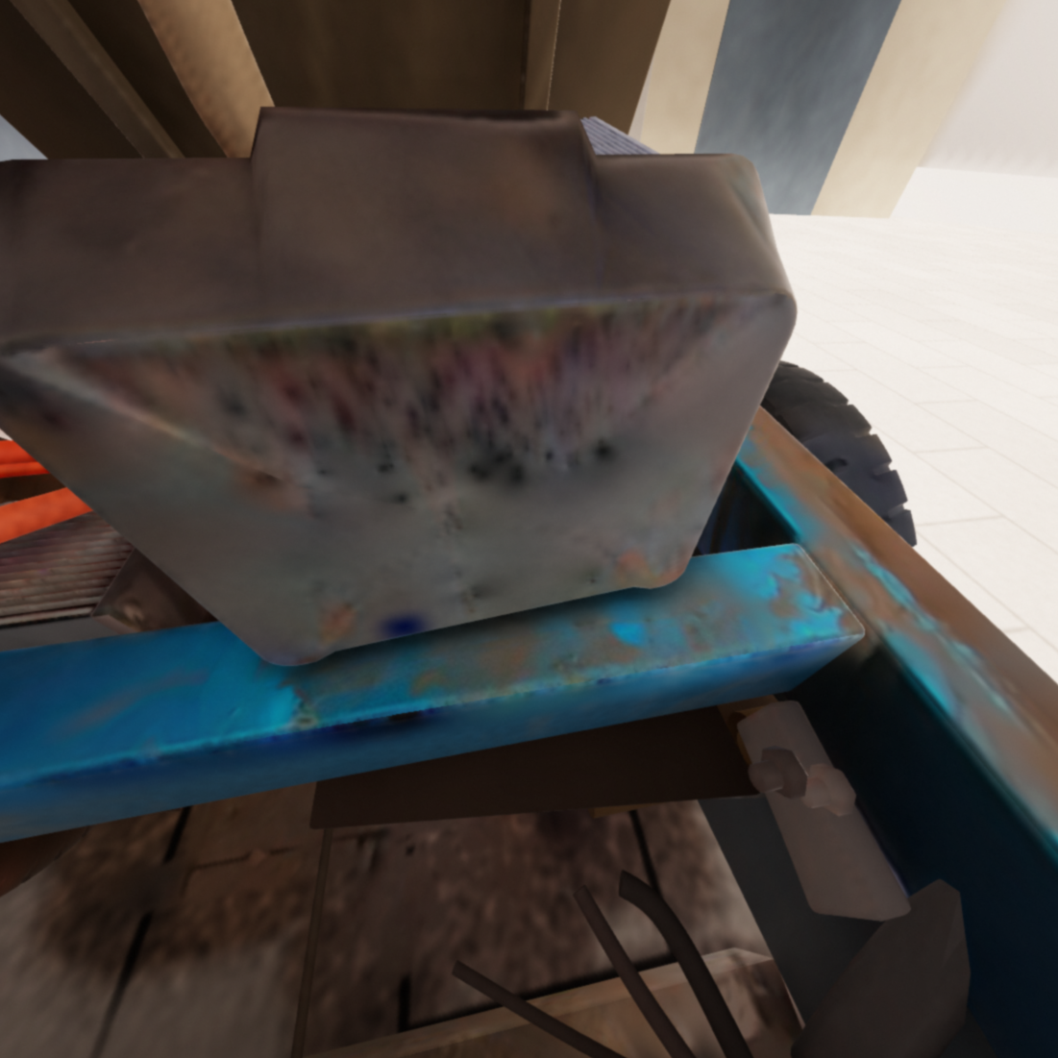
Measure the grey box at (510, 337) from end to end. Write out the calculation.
Actual size ≈ 13.5 cm
Edge pixels: (14, 441), (788, 280)
Apparent size = √((788 - 14)² + (441 - 280)²) = 791 px
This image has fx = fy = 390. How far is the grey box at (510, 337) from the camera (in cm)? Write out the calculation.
Distance from the camera = focal length × actual size / apparent size = 390 × 13.5 / 791 = 6.7 cm
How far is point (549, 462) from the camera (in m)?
0.093
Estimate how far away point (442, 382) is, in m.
0.073
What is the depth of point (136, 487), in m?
0.071
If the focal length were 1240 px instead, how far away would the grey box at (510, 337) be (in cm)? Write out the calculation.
Distance from the camera = focal length × actual size / apparent size = 1240 × 13.5 / 791 = 21.2 cm
